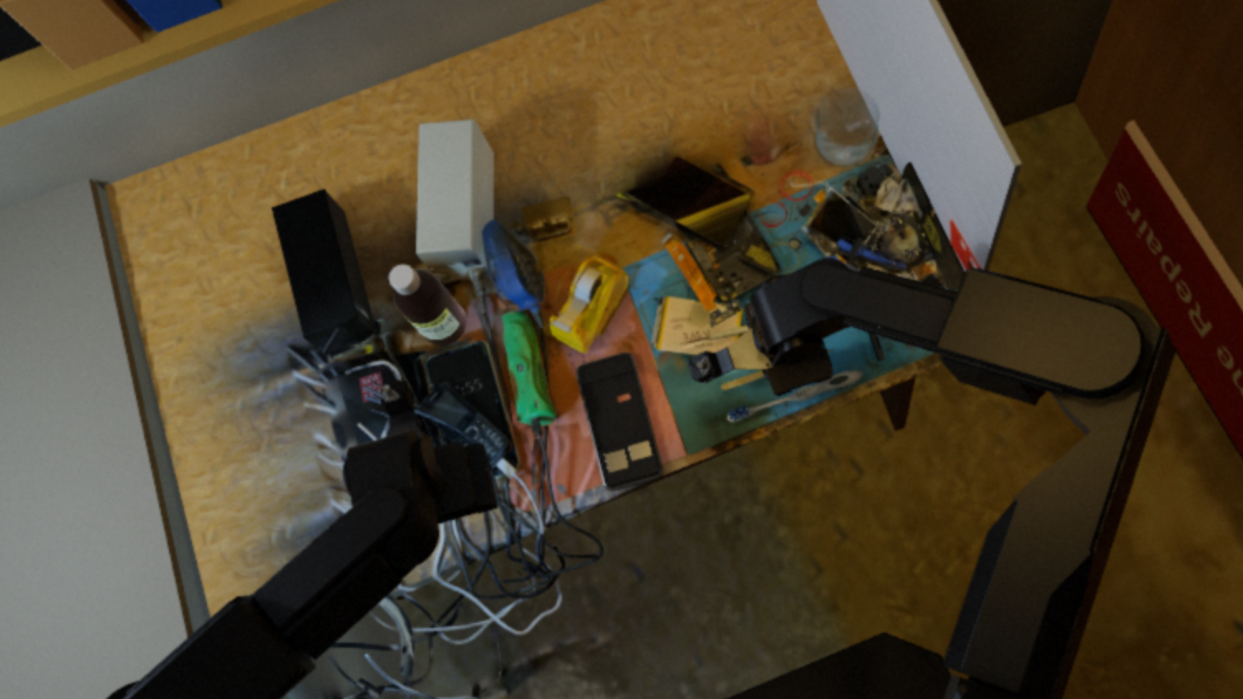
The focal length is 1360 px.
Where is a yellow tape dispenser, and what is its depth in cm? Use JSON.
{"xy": [590, 289], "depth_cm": 153.2}
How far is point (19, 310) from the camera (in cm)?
167.0
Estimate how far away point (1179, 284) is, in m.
2.149
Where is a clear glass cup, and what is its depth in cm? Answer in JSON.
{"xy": [841, 115], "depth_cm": 152.5}
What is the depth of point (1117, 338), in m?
1.108
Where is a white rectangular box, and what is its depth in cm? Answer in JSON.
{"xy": [469, 171], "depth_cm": 153.9}
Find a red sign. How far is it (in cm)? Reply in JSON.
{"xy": [1180, 257], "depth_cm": 210.0}
